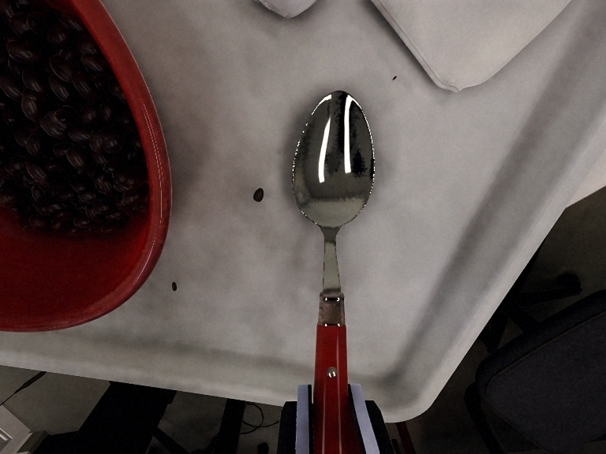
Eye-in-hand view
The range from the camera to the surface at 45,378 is 50.0 inches.
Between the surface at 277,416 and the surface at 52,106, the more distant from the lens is the surface at 277,416.
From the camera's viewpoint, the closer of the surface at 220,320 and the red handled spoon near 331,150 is the red handled spoon near 331,150.
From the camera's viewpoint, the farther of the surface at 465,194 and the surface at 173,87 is the surface at 465,194.
